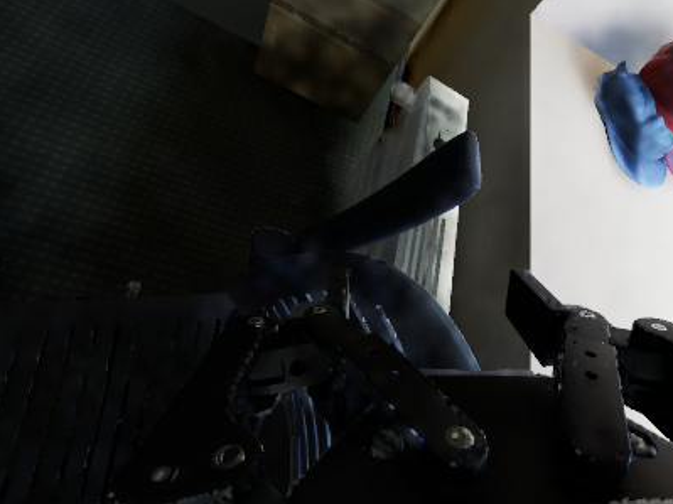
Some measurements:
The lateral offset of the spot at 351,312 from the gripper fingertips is 3.6 cm to the left.
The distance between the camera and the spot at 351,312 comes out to 32.9 cm.
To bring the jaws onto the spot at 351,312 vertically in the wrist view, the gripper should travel 9.0 cm down.
